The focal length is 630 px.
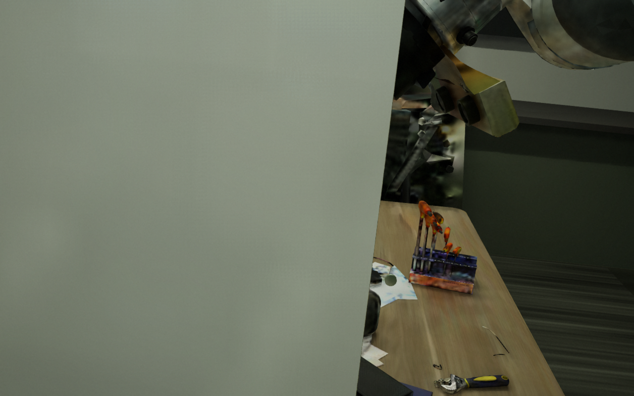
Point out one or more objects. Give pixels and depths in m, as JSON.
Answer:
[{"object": "hex key", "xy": [428, 211], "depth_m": 1.810}]

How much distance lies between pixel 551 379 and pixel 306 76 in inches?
51.36

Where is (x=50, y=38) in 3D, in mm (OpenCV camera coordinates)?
(-166, -100, 395)

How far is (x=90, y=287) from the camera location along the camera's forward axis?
1.457 ft

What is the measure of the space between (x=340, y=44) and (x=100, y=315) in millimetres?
252

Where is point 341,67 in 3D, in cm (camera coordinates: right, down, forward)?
(1.5, -8.0, 38.8)

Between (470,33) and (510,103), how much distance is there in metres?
0.057

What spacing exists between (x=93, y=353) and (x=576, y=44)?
0.397 meters

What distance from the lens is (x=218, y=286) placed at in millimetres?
437

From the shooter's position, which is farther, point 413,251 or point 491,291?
point 413,251

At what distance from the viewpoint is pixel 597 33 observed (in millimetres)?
373

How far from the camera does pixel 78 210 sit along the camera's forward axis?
0.428 meters

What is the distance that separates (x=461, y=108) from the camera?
0.479 m

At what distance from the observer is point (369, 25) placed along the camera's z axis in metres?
0.380

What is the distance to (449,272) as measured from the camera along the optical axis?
1914 mm

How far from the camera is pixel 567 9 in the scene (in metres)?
0.379

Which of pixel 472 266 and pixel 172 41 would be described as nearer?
pixel 172 41

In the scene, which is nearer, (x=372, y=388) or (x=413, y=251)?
(x=372, y=388)
